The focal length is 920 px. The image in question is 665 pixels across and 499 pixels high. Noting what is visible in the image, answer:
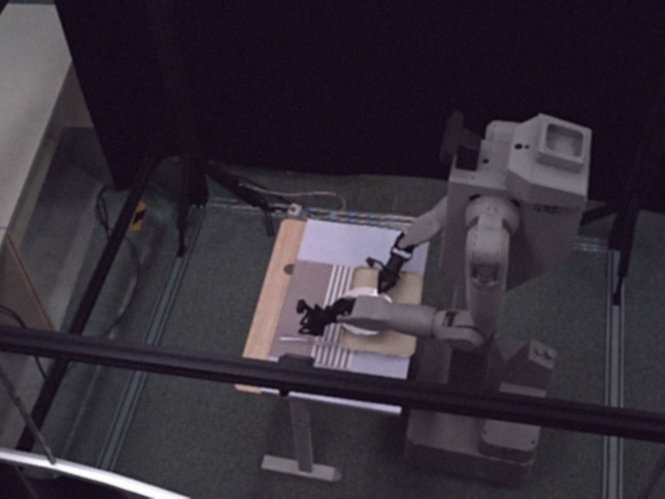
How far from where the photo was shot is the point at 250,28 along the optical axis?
4122 mm

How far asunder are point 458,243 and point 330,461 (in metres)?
1.368

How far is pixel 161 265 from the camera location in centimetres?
444.6

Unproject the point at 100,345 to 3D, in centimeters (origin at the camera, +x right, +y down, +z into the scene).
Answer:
(-44.6, 18.5, 176.7)

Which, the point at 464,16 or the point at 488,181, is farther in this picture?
the point at 464,16

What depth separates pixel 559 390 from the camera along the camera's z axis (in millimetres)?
3974

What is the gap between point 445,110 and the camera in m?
4.384

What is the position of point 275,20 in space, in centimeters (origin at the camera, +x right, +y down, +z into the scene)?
(-25.1, -101.4, 407.4)

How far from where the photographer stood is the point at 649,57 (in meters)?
3.911

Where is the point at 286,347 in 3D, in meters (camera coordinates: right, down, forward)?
(-0.167, 0.354, 3.322)

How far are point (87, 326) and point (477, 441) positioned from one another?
6.100ft

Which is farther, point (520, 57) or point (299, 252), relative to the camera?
point (520, 57)

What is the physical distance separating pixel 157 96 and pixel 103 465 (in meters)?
1.811

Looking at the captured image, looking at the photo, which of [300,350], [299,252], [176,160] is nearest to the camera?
[300,350]

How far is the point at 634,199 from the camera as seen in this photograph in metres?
4.098

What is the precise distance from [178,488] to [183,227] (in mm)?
1265

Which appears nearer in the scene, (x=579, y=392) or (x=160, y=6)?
(x=160, y=6)

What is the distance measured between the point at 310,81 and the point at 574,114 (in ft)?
4.023

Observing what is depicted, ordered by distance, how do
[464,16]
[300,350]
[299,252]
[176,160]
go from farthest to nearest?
1. [176,160]
2. [464,16]
3. [299,252]
4. [300,350]

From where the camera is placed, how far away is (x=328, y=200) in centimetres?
468.5

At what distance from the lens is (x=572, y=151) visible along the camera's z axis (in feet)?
8.432

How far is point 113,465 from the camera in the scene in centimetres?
377.9

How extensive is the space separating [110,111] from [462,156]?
2268mm
